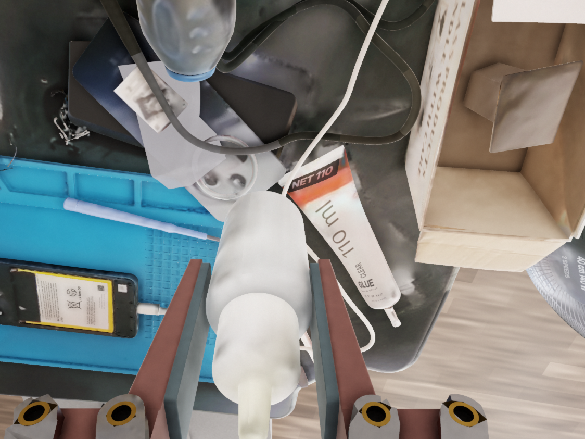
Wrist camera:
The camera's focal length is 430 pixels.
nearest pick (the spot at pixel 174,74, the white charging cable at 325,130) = spot at pixel 174,74
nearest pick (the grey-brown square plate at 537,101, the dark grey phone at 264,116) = grey-brown square plate
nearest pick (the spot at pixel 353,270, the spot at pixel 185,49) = spot at pixel 185,49
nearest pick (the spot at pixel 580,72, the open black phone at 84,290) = spot at pixel 580,72
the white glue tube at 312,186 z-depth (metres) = 0.369
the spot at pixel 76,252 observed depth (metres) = 0.399
